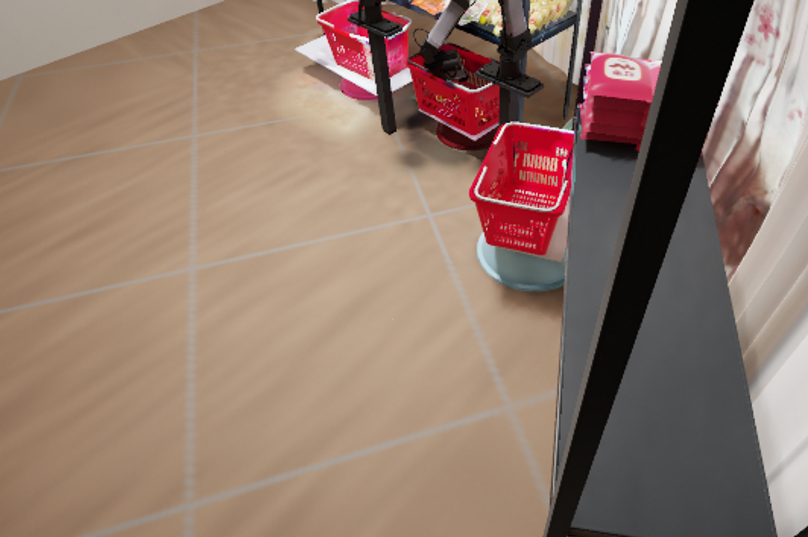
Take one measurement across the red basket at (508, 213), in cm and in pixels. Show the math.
True size: about 39.7 cm
Edges: (508, 248), (533, 124)
Size in pixels = sqrt((533 - 508)^2 + (248 - 124)^2) = 126 px
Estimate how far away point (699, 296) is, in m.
1.141
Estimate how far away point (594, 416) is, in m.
0.578
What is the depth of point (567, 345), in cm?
106.3
